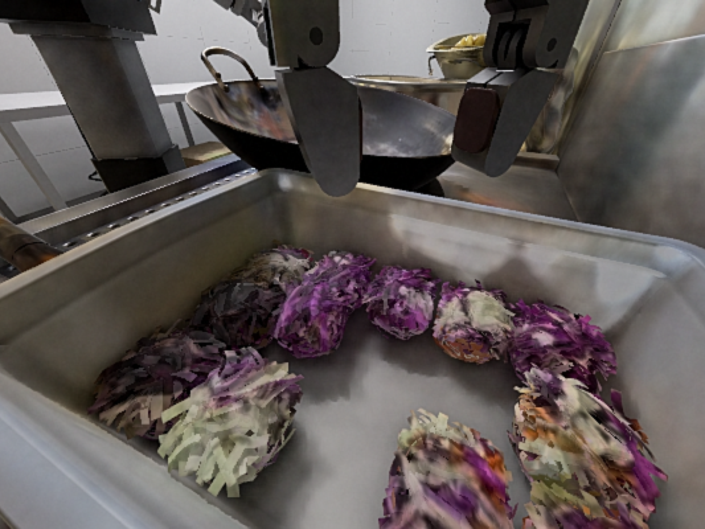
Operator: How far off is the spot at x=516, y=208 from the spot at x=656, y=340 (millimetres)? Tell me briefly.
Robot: ~365 mm
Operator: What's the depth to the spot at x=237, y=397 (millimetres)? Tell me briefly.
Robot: Around 166 mm.
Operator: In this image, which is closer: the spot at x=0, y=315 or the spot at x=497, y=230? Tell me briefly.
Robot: Going with the spot at x=0, y=315.
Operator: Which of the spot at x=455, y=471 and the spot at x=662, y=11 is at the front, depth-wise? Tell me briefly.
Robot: It's the spot at x=455, y=471.
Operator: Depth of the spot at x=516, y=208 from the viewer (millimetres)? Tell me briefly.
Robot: That's 504 mm.
